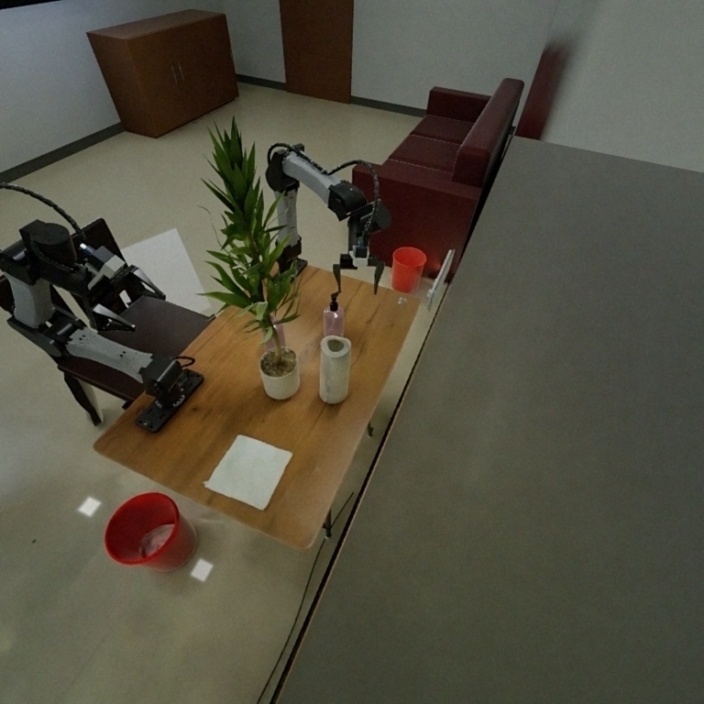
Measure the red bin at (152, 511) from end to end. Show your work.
True span ≈ 31.7 cm
Edge pixels: (108, 522), (196, 538)
Span in the image = √((196 − 108)² + (538 − 522)²) = 89 px
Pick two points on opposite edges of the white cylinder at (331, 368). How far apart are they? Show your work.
True span ≈ 7.6 cm
Edge pixels: (320, 368), (350, 370)
Span in the image = √((350 − 320)² + (370 − 368)²) = 30 px
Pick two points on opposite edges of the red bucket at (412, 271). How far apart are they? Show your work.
True span ≈ 18.3 cm
Edge pixels: (393, 265), (421, 274)
Span in the image = √((421 − 393)² + (274 − 265)²) = 29 px
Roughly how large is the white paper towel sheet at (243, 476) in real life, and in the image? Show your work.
True span ≈ 14.7 cm
Edge pixels: (232, 498), (261, 441)
Span in the image = √((261 − 232)² + (498 − 441)²) = 64 px
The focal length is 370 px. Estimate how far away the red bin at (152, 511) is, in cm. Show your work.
Depth = focal length × true span ÷ span in the image = 370 × 31.7 ÷ 89 = 131.8 cm
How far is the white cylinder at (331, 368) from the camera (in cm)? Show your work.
Depth = focal length × true span ÷ span in the image = 370 × 7.6 ÷ 30 = 93.7 cm
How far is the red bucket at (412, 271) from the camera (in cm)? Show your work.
Depth = focal length × true span ÷ span in the image = 370 × 18.3 ÷ 29 = 233.5 cm
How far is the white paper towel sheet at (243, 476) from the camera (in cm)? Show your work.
Depth = focal length × true span ÷ span in the image = 370 × 14.7 ÷ 64 = 85.0 cm
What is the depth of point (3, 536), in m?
1.437
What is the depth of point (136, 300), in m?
1.683
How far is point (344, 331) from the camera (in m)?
1.224
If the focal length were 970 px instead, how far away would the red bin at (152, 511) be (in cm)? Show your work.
Depth = focal length × true span ÷ span in the image = 970 × 31.7 ÷ 89 = 345.5 cm
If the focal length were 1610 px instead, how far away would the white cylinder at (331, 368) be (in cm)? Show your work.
Depth = focal length × true span ÷ span in the image = 1610 × 7.6 ÷ 30 = 407.9 cm
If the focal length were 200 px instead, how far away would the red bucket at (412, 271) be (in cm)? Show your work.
Depth = focal length × true span ÷ span in the image = 200 × 18.3 ÷ 29 = 126.2 cm
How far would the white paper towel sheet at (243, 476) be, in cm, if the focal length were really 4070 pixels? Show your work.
Depth = focal length × true span ÷ span in the image = 4070 × 14.7 ÷ 64 = 934.8 cm
